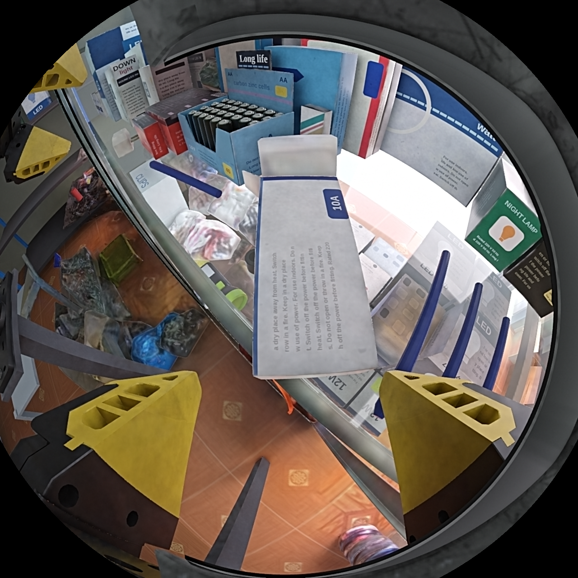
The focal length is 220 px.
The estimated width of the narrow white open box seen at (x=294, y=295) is 58 millimetres.
